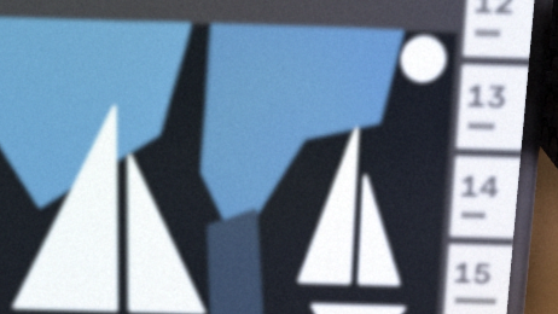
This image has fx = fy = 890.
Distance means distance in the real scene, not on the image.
Between the spot at pixel (426, 40) and the spot at pixel (262, 204), the distance is 1.2 inches.
The camera is separated from the spot at pixel (114, 79) by 4.5 inches.
The segment joining the spot at pixel (192, 137) and the spot at pixel (114, 79) has a length of 0.5 inches.
The estimated depth of the spot at pixel (426, 40) from the camera is 4.4 inches.
The distance between the lens and the spot at pixel (405, 202) is 4.6 inches.
The depth of the spot at pixel (192, 137) is 4.5 inches.
The spot at pixel (213, 298) lies at roughly 4.7 inches from the camera.
